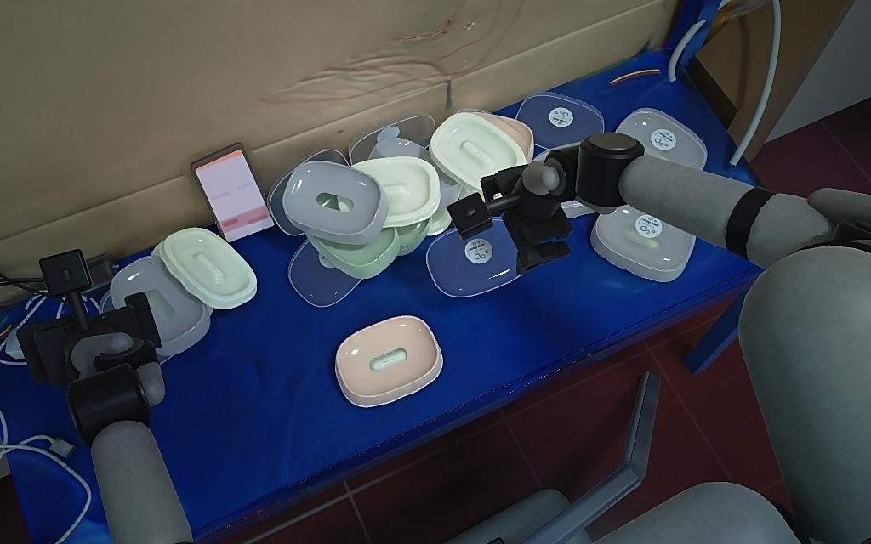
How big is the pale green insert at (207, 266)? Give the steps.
True span: about 13.9 cm
Endpoints: (173, 232), (244, 303)
Apparent span = sqrt((244 - 173)^2 + (303 - 232)^2) = 100 px
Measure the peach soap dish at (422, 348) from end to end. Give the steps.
True span: about 13.5 cm
Endpoints: (339, 380), (436, 340)
Apparent span = sqrt((436 - 339)^2 + (380 - 340)^2) = 105 px
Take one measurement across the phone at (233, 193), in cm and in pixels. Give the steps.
True span: about 7.5 cm
Endpoints: (207, 205), (259, 182)
Apparent span = sqrt((259 - 207)^2 + (205 - 182)^2) = 57 px
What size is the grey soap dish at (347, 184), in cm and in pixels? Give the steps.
True span: about 14.0 cm
Endpoints: (285, 188), (386, 217)
Apparent span = sqrt((386 - 285)^2 + (217 - 188)^2) = 105 px
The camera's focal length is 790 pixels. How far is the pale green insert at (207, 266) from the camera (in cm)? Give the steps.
Distance = focal length * true span / apparent span = 790 * 13.9 / 100 = 109.8 cm
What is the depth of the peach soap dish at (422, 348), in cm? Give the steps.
Distance = focal length * true span / apparent span = 790 * 13.5 / 105 = 101.6 cm
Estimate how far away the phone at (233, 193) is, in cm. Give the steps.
Distance = focal length * true span / apparent span = 790 * 7.5 / 57 = 103.9 cm
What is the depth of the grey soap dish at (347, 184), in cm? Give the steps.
Distance = focal length * true span / apparent span = 790 * 14.0 / 105 = 105.3 cm
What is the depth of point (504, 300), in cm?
108.8
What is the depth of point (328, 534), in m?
1.513
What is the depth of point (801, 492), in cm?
37.0
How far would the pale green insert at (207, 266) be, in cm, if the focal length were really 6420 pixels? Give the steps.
Distance = focal length * true span / apparent span = 6420 * 13.9 / 100 = 892.4 cm
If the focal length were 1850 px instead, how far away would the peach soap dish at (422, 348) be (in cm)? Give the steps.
Distance = focal length * true span / apparent span = 1850 * 13.5 / 105 = 237.9 cm
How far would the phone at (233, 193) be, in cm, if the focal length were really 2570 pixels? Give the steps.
Distance = focal length * true span / apparent span = 2570 * 7.5 / 57 = 338.2 cm
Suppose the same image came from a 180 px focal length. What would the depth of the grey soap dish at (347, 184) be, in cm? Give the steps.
Distance = focal length * true span / apparent span = 180 * 14.0 / 105 = 24.0 cm
